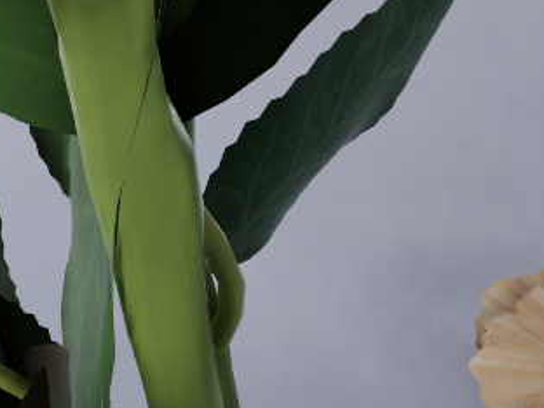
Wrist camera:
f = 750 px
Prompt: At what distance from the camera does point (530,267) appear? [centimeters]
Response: 47.7 cm

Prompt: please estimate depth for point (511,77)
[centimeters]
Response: 44.6 cm

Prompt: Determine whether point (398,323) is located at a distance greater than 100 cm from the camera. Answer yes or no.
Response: no

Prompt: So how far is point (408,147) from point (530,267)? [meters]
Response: 0.106 m

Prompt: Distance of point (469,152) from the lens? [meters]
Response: 0.461 m

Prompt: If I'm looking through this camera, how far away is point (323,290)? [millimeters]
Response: 499 mm

